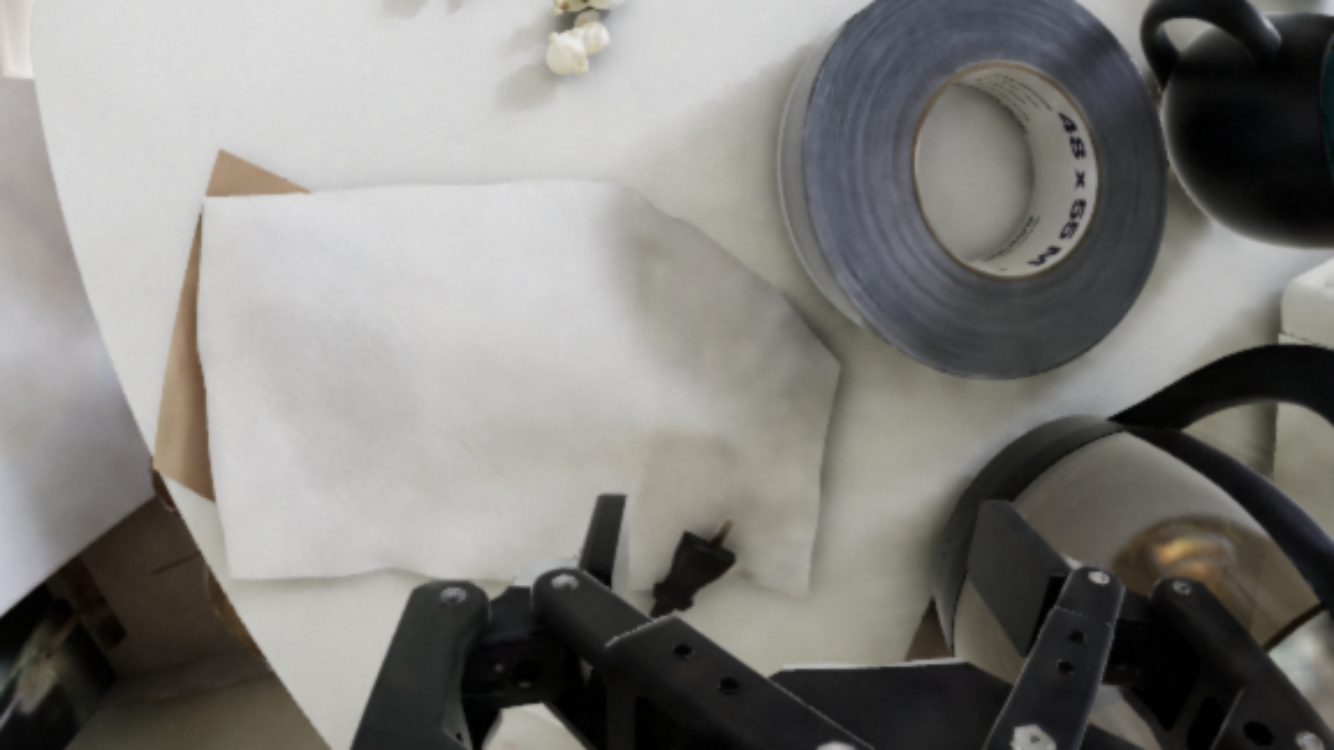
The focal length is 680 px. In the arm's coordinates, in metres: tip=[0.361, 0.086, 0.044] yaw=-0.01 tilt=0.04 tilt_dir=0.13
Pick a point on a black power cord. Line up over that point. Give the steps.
Black power cord: at (679, 584)
Spot straight below the gripper: (748, 396)
Error right in the image ≈ -0.024 m
Error up in the image ≈ -0.084 m
Image right, in the arm's axes = (cos(yaw), sin(yaw)) = (cos(-0.01), sin(-0.01)) = (1.000, -0.010)
Image up, in the arm's axes = (-sin(yaw), cos(yaw)) = (0.010, 1.000)
Move = error right × image right + error up × image up = -0.024 × (1.000, -0.010) + (-0.084) × (0.010, 1.000) = (-0.025, -0.084) m
New position = tip + move = (0.361, 0.086) + (-0.025, -0.084) = (0.336, 0.002) m
Length of the move = √((-0.025)² + (-0.084)²) = 0.088 m
Lined up already (within 0.02 m)? 0.088 ≥ 0.02, so no
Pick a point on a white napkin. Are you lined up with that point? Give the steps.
White napkin: at (327, 410)
Spot straight below the gripper: (748, 396)
Error right in the image ≈ -0.179 m
Error up in the image ≈ -0.011 m
Image right, in the arm's axes = (cos(yaw), sin(yaw)) = (cos(-0.01), sin(-0.01)) = (1.000, -0.010)
Image up, in the arm's axes = (-sin(yaw), cos(yaw)) = (0.010, 1.000)
Move = error right × image right + error up × image up = -0.179 × (1.000, -0.010) + (-0.011) × (0.010, 1.000) = (-0.179, -0.009) m
New position = tip + move = (0.361, 0.086) + (-0.179, -0.009) = (0.182, 0.077) m
Length of the move = √((-0.179)² + (-0.009)²) = 0.179 m
Lined up (within 0.02 m)? 0.179 ≥ 0.02, so no
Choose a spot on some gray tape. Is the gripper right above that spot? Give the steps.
Gray tape: at (1089, 186)
Spot straight below the gripper: (748, 396)
Error right in the image ≈ 0.123 m
Error up in the image ≈ 0.097 m
Image right, in the arm's axes = (cos(yaw), sin(yaw)) = (cos(-0.01), sin(-0.01)) = (1.000, -0.010)
Image up, in the arm's axes = (-sin(yaw), cos(yaw)) = (0.010, 1.000)
Move = error right × image right + error up × image up = 0.123 × (1.000, -0.010) + 0.097 × (0.010, 1.000) = (0.124, 0.096) m
New position = tip + move = (0.361, 0.086) + (0.124, 0.096) = (0.485, 0.182) m
Length of the move = √(0.124² + 0.096²) = 0.157 m
Lined up (within 0.02 m)? 0.157 ≥ 0.02, so no
